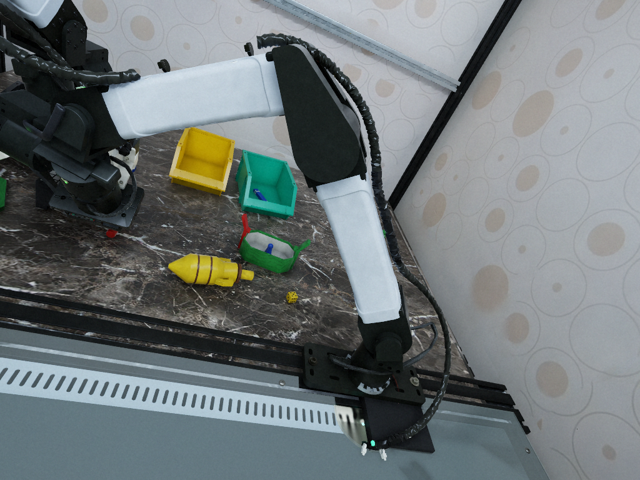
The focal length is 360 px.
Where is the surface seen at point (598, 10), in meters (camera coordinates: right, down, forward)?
(0.562, -0.463, 0.719)

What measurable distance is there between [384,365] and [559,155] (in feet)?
1.863

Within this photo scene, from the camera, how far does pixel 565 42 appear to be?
0.774 metres

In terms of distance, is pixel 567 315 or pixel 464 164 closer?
pixel 567 315

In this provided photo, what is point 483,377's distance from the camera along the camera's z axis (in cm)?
74.2

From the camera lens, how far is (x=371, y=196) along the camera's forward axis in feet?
1.268

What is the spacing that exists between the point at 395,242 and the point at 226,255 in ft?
1.202

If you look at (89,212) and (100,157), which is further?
(89,212)

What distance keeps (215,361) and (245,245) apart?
0.244 meters

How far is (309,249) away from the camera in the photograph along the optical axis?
0.797 metres

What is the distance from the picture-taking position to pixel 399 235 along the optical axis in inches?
41.13

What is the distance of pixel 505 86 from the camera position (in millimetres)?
919

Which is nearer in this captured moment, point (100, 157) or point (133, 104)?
point (133, 104)

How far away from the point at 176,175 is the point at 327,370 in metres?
0.519

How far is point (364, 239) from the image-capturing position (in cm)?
40.0

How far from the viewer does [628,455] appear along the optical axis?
19.01 inches

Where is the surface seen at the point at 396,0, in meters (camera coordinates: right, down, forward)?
(0.202, -0.631, 0.941)
